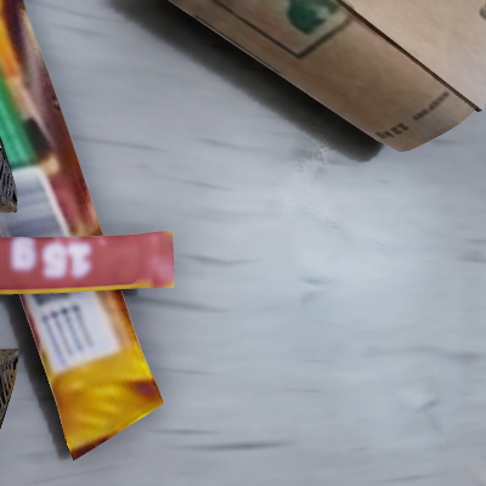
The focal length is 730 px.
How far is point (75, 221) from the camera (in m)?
0.235
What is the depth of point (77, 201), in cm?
23.6
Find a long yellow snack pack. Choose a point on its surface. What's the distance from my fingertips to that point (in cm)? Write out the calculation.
Where the fingertips would meet: pixel (3, 280), depth ≈ 19.6 cm
Long yellow snack pack: pixel (7, 271), depth ≈ 21.9 cm
Ahead = object depth - fingertip depth = 21.9 - 19.6 = 2.3 cm
Right of the fingertips ≈ -0.7 cm
Down from the fingertips ≈ -0.2 cm
Total distance = √(ahead² + right² + down²) = √(2.3² + (-0.7)² + (-0.2)²) = 2.4 cm
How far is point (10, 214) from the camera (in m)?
0.228
